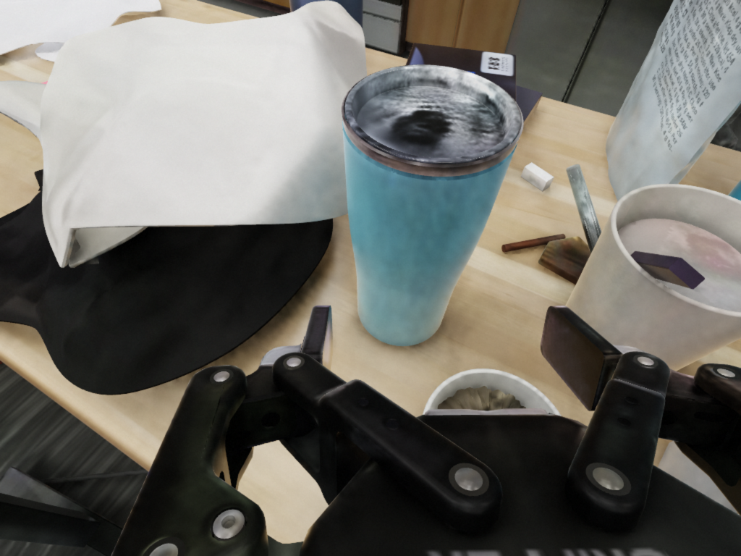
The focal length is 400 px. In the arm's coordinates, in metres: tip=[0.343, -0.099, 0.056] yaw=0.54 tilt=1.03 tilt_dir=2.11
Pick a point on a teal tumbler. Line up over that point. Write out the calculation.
Teal tumbler: pixel (409, 295)
Where the gripper would land: (403, 414)
Gap right in the picture: about 0.001 m
Gap up in the picture: about 0.048 m
Picture right, in the arm's axes = (cos(yaw), sin(yaw)) = (cos(0.54), sin(0.54)) = (0.858, 0.514)
Picture up, in the arm's axes = (-sin(yaw), cos(yaw)) = (-0.514, 0.858)
Move = gap right * picture right + gap up * picture up = 0.001 * (0.858, 0.514) + 0.048 * (-0.514, 0.858) = (-0.024, 0.042) m
New position = tip + move = (0.343, -0.099) + (-0.024, 0.042) = (0.319, -0.057) m
Distance to move = sqrt((-0.024)^2 + 0.042^2) = 0.048 m
Lined up before moving (within 0.02 m)? 0.048 >= 0.02, so no
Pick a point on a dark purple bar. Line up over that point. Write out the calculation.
Dark purple bar: pixel (666, 263)
Where the gripper would land: (403, 414)
Gap right in the picture: about 0.112 m
Gap up in the picture: about 0.023 m
Picture right, in the arm's axes = (cos(yaw), sin(yaw)) = (cos(0.54), sin(0.54)) = (0.858, 0.514)
Picture up, in the arm's axes = (-sin(yaw), cos(yaw)) = (-0.514, 0.858)
Move = gap right * picture right + gap up * picture up = 0.112 * (0.858, 0.514) + 0.023 * (-0.514, 0.858) = (0.084, 0.077) m
New position = tip + move = (0.343, -0.099) + (0.084, 0.077) = (0.427, -0.022) m
Distance to move = sqrt(0.084^2 + 0.077^2) = 0.114 m
Lined up before moving (within 0.02 m)? 0.114 >= 0.02, so no
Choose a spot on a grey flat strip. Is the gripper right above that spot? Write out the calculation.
Grey flat strip: pixel (579, 190)
Where the gripper would land: (403, 414)
Gap right in the picture: about 0.142 m
Gap up in the picture: about 0.148 m
Picture right, in the arm's axes = (cos(yaw), sin(yaw)) = (cos(0.54), sin(0.54)) = (0.858, 0.514)
Picture up, in the arm's axes = (-sin(yaw), cos(yaw)) = (-0.514, 0.858)
Move = gap right * picture right + gap up * picture up = 0.142 * (0.858, 0.514) + 0.148 * (-0.514, 0.858) = (0.046, 0.200) m
New position = tip + move = (0.343, -0.099) + (0.046, 0.200) = (0.389, 0.101) m
Distance to move = sqrt(0.046^2 + 0.200^2) = 0.205 m
Lined up (within 0.02 m)? 0.205 >= 0.02, so no
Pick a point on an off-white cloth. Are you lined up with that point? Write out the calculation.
Off-white cloth: pixel (229, 126)
Where the gripper would land: (403, 414)
Gap right in the picture: about -0.111 m
Gap up in the picture: about 0.134 m
Picture right, in the arm's axes = (cos(yaw), sin(yaw)) = (cos(0.54), sin(0.54)) = (0.858, 0.514)
Picture up, in the arm's axes = (-sin(yaw), cos(yaw)) = (-0.514, 0.858)
Move = gap right * picture right + gap up * picture up = -0.111 * (0.858, 0.514) + 0.134 * (-0.514, 0.858) = (-0.164, 0.058) m
New position = tip + move = (0.343, -0.099) + (-0.164, 0.058) = (0.179, -0.041) m
Distance to move = sqrt((-0.164)^2 + 0.058^2) = 0.174 m
Lined up (within 0.02 m)? 0.174 >= 0.02, so no
